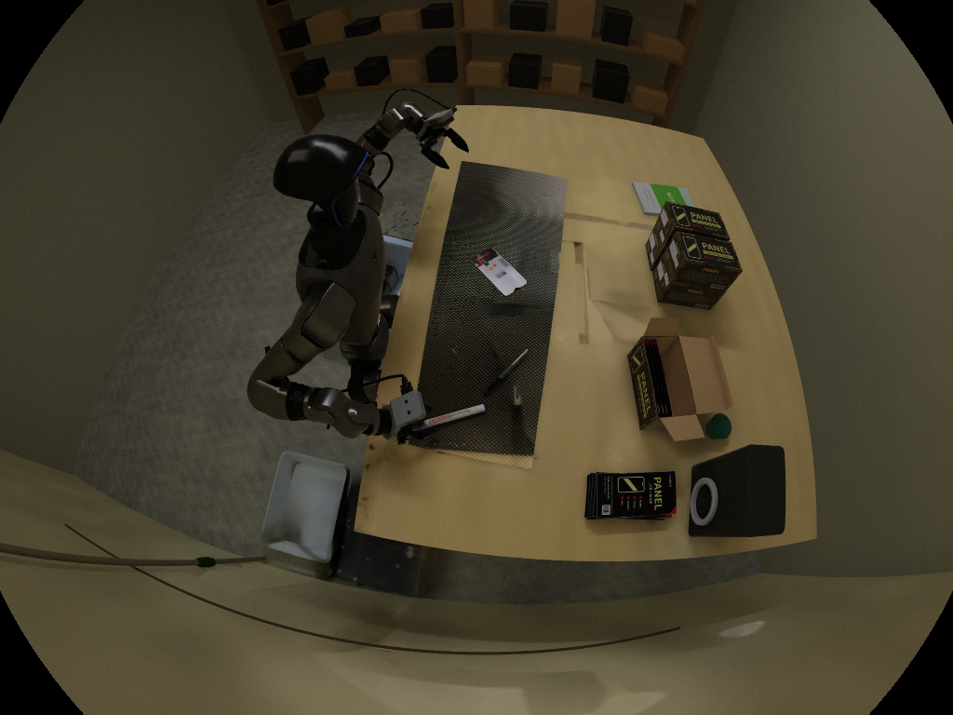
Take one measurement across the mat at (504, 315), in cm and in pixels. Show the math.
Actual size ≈ 28.6 cm
Endpoints: (432, 303), (551, 323)
Apparent size = √((551 − 432)² + (323 − 303)²) = 121 px
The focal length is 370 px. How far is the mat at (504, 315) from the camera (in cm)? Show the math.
Distance from the camera = focal length × actual size / apparent size = 370 × 28.6 / 121 = 87.5 cm
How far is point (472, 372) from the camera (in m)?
0.78
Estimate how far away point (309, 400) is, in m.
0.58
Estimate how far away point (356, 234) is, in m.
0.58
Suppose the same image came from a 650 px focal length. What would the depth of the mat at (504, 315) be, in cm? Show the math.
Distance from the camera = focal length × actual size / apparent size = 650 × 28.6 / 121 = 153.6 cm
